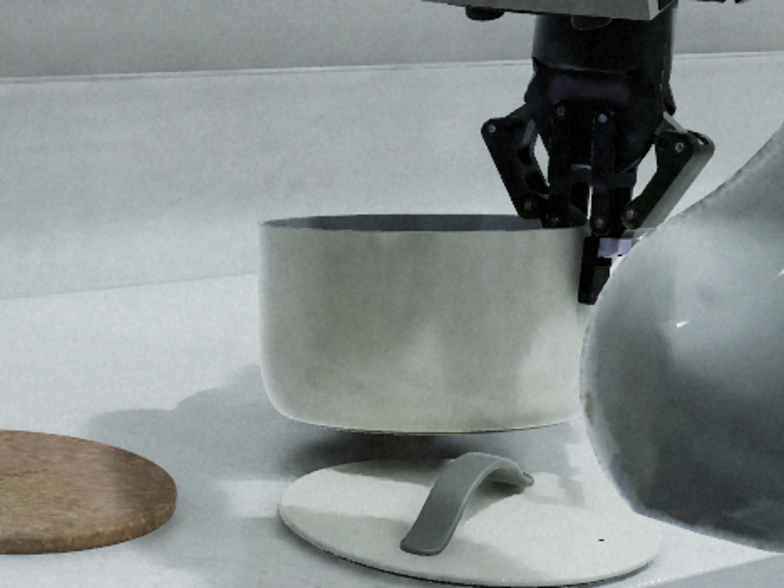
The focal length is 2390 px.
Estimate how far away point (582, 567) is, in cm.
119.3
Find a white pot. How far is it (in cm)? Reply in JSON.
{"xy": [426, 297], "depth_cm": 127.0}
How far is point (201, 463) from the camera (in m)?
1.335
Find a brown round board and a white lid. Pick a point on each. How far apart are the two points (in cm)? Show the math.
Brown round board: pixel (0, 508), depth ≈ 120.1 cm
White lid: pixel (382, 508), depth ≈ 125.8 cm
Offset across the image ≈ 19.3 cm
Depth offset = 125.8 − 120.1 = 5.7 cm
Straight-line distance = √(offset across the image² + depth offset²) = √(19.3² + 5.7²) = 20.1 cm
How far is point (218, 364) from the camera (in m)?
1.545
